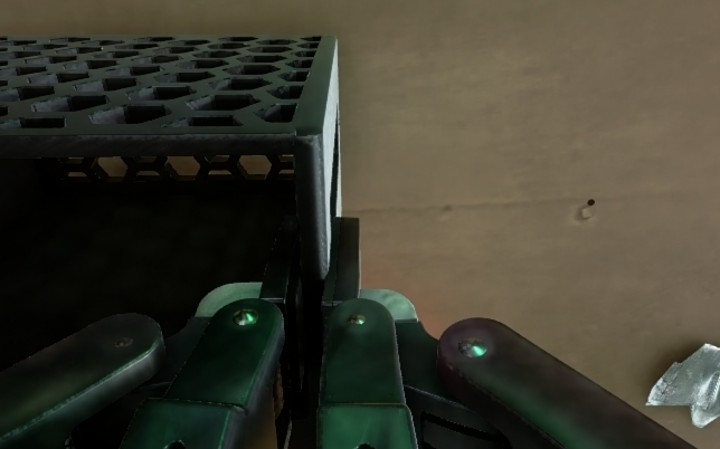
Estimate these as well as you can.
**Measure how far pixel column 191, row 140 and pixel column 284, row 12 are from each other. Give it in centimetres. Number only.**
14.9

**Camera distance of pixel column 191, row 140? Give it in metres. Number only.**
0.087

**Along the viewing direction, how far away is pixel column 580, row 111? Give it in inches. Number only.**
9.2

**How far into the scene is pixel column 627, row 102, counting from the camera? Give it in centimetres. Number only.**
23.2

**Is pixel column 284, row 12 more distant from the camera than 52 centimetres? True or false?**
false

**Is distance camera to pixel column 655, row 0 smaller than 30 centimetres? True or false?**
true

